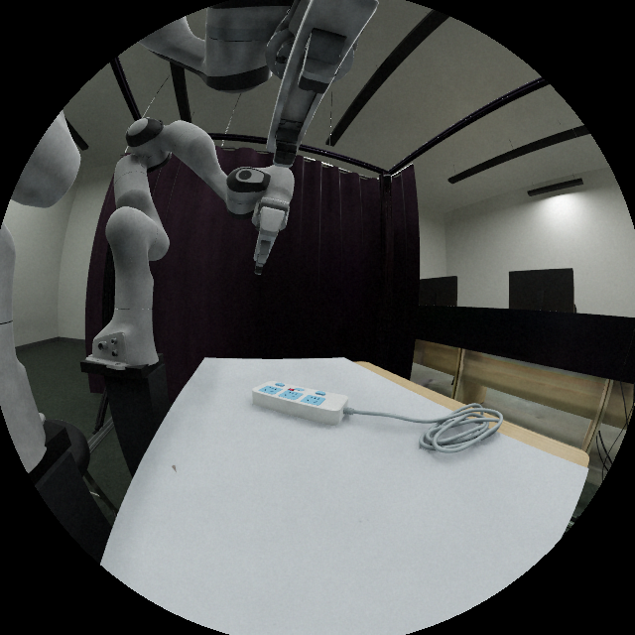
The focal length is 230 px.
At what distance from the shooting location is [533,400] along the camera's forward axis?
0.902 m

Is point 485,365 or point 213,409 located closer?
point 213,409

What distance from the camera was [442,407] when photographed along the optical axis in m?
0.383

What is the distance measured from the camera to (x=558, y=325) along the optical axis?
77.9 centimetres

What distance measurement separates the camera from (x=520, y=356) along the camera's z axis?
3.365ft

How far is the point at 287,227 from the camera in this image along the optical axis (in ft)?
5.443

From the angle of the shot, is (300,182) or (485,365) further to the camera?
(300,182)

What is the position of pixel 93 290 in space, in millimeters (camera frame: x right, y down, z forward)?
(-1776, -217, 1166)

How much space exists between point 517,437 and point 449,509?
0.251 meters

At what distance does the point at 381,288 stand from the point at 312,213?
0.820 meters

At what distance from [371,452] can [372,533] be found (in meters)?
0.131

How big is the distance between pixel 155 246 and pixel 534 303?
2006mm

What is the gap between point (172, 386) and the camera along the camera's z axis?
4.599 feet

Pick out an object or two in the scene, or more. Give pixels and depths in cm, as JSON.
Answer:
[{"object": "white power strip", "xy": [311, 401], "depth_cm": 35.4}, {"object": "grey coiled power cord", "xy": [452, 445], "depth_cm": 23.8}]

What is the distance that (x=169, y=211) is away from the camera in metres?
1.345

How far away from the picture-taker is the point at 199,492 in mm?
154

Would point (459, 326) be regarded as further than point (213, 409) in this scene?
Yes

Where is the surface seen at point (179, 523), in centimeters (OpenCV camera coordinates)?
(-11.6, 17.3, 10.8)
